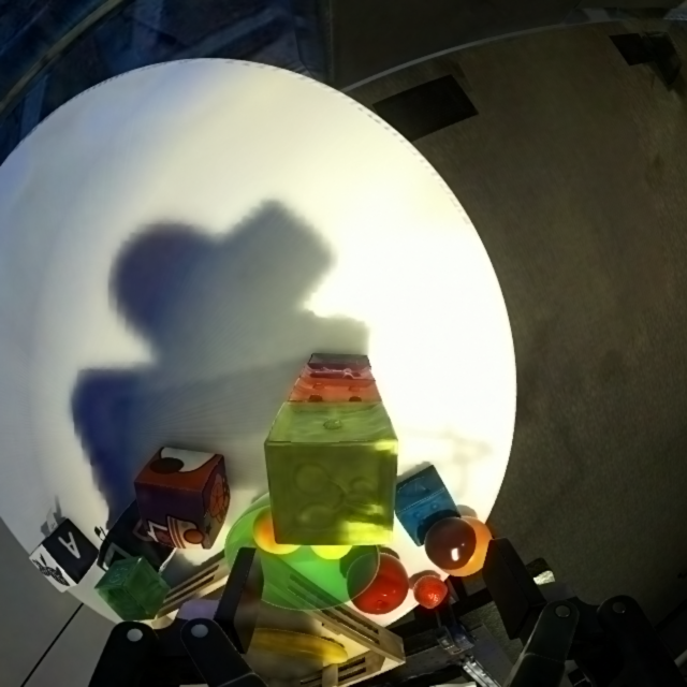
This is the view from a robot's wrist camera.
Prompt: So which is further, the picture block at 180,501 or the banana at 306,649? Tell me briefly.
Response: That would be the banana.

Prompt: What's the distance from my viewpoint to the yellow block at 313,463? Tell me briefly.
Response: Around 14 cm.

Prompt: Order the dark red toy plum at 452,534 and the small red fruit at 428,590 by distance to the camera: which is closest? Tell me briefly.
Response: Pretty sure it's the dark red toy plum.

